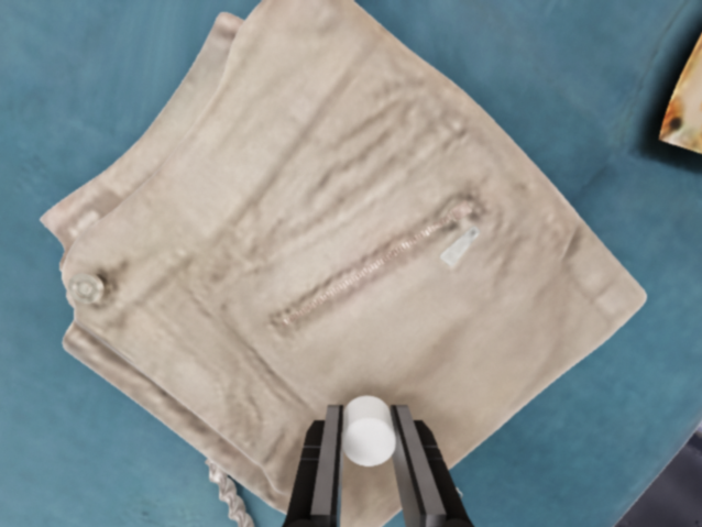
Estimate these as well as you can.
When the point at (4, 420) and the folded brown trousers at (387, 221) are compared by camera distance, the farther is the point at (4, 420).
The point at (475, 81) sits 5 inches from the camera.
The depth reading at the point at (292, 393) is 4 inches.
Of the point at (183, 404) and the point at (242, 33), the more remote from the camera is the point at (183, 404).
